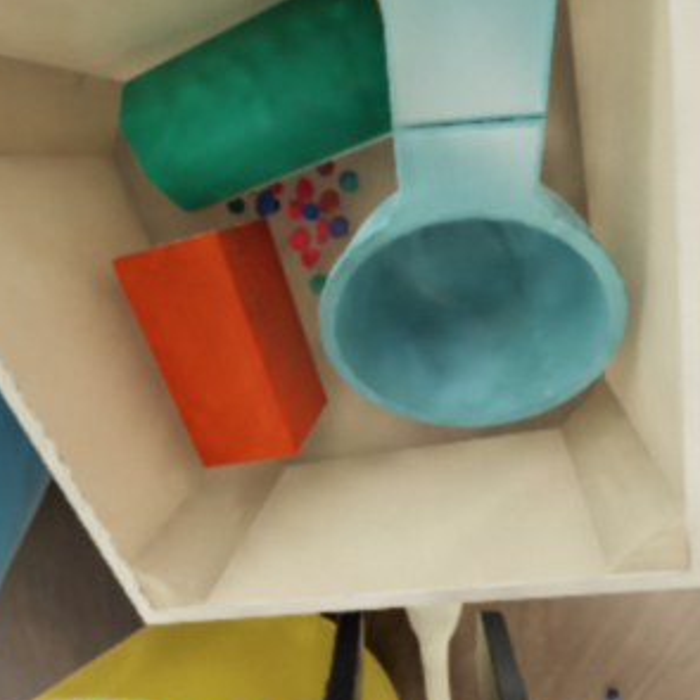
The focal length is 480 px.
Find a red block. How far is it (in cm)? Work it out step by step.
Location: (198, 288)
Edges: (188, 237), (262, 460)
Apparent size = √((262 − 188)² + (460 − 237)²) = 235 px
Actual size ≈ 5.9 cm
Depth = focal length × actual size / apparent size = 480 × 5.9 / 235 = 12.1 cm
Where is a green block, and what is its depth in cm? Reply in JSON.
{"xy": [257, 124], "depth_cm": 9.7}
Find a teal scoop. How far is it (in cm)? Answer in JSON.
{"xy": [494, 302], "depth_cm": 12.9}
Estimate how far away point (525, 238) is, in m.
0.114
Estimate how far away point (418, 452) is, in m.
0.155
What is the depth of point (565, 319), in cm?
11.6
